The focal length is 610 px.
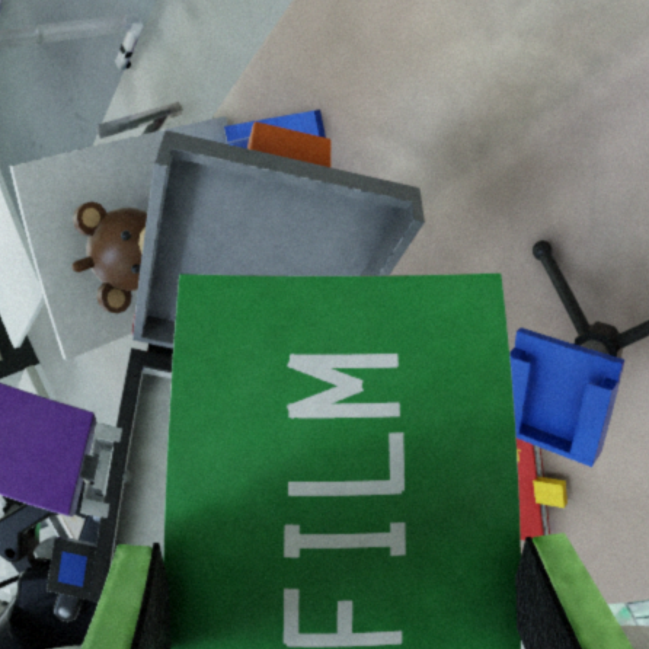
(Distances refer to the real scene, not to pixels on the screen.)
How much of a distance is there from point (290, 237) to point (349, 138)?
0.947ft

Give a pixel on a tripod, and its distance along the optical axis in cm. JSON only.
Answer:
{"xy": [543, 386], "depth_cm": 30.8}

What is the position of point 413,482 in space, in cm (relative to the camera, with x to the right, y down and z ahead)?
(1.7, 3.2, 11.7)

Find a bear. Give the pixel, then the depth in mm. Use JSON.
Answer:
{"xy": [109, 251], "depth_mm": 434}

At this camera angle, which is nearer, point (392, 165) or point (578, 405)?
point (578, 405)

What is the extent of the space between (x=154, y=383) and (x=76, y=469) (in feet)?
0.173

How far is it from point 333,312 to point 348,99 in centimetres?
37.3

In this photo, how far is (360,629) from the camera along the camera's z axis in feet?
0.360

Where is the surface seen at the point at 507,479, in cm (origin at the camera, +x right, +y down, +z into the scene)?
(3.6, 3.2, 11.7)

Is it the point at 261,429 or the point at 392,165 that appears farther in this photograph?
the point at 392,165

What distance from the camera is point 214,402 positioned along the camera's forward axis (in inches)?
4.71

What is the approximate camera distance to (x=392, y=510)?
4.55 inches

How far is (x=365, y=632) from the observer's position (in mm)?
109

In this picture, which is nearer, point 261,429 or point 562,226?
point 261,429

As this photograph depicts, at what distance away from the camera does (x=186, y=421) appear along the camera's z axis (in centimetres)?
11.9

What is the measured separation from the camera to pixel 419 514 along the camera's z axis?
0.115 metres

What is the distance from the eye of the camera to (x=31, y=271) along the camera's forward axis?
1341 millimetres

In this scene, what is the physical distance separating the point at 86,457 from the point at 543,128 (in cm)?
31.9

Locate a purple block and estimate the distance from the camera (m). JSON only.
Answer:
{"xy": [48, 447], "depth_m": 0.231}

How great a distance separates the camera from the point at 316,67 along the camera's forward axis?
0.463 m

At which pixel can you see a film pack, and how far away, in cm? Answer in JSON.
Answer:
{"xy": [297, 384], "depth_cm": 12.1}
